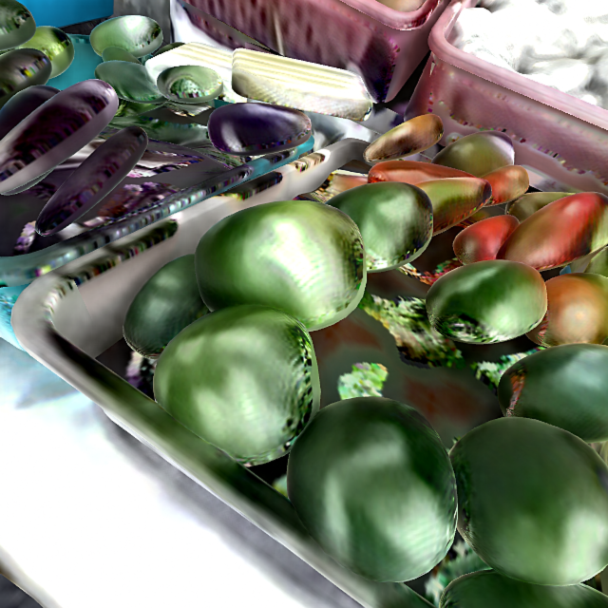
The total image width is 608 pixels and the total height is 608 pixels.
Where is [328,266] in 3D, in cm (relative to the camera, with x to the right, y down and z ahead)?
(1.0, -1.5, 13.4)

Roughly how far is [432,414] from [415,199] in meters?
0.122

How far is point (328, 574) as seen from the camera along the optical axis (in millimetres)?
102

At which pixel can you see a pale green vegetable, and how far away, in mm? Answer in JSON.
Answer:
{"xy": [125, 28], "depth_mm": 337}

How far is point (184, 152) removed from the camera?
289mm

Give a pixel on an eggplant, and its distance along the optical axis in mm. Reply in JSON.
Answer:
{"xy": [84, 122], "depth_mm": 170}

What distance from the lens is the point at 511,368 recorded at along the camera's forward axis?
184mm

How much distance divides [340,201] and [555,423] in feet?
0.513

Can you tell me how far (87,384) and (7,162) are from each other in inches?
4.26

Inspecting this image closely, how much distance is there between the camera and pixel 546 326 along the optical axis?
0.726 feet

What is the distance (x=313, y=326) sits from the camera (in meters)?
0.146

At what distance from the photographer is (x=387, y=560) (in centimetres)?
9.7

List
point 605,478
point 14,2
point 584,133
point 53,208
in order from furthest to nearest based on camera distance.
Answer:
point 584,133
point 14,2
point 53,208
point 605,478

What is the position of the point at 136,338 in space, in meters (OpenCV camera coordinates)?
(-0.077, 0.016, 0.155)

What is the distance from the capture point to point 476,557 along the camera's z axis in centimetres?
15.0

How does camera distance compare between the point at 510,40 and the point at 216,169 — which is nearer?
the point at 216,169

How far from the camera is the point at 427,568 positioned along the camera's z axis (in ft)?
0.330

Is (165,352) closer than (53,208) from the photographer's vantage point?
Yes

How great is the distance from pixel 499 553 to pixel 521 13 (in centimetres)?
43.9
